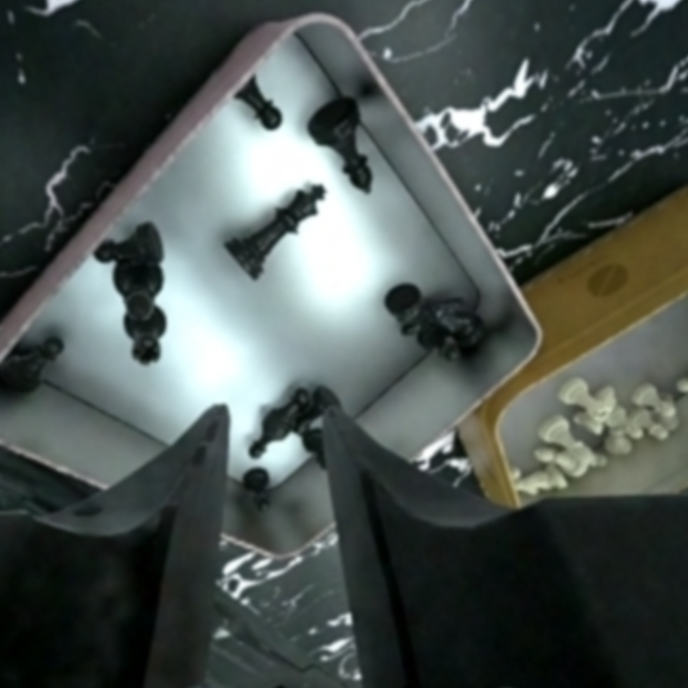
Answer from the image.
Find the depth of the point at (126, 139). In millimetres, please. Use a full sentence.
The depth of the point at (126, 139) is 158 mm.

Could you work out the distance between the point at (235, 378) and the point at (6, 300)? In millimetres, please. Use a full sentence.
The distance from the point at (235, 378) to the point at (6, 300) is 102 mm.

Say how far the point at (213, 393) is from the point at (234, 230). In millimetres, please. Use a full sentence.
In the real scene, the point at (213, 393) and the point at (234, 230) are separated by 82 mm, point to point.

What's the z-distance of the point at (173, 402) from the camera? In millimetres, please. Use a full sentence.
The depth of the point at (173, 402) is 214 mm.

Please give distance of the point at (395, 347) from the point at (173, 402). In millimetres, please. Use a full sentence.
The segment joining the point at (395, 347) and the point at (173, 402) has a length of 118 mm.

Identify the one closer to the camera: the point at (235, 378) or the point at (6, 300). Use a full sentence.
Of the point at (235, 378) and the point at (6, 300), nearest the camera position is the point at (6, 300).

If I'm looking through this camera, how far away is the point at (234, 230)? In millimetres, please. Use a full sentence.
The range from the camera to the point at (234, 230) is 185 mm.

